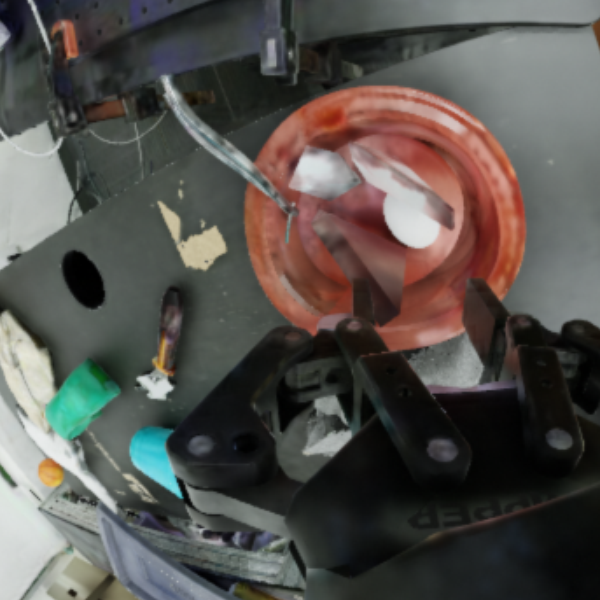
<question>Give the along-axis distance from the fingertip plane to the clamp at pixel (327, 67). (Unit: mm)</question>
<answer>164 millimeters</answer>
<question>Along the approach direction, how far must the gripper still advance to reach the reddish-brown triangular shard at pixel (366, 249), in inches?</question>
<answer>2.7 inches</answer>
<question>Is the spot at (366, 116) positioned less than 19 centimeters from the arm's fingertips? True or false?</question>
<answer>true</answer>
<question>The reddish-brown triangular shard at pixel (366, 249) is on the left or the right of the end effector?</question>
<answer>left</answer>
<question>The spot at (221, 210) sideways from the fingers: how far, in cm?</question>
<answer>left: 12.9 centimeters</answer>
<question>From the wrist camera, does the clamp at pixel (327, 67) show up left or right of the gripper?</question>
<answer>left</answer>
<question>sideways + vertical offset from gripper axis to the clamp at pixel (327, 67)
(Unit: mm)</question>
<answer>left: 42 millimeters, up: 109 millimeters</answer>
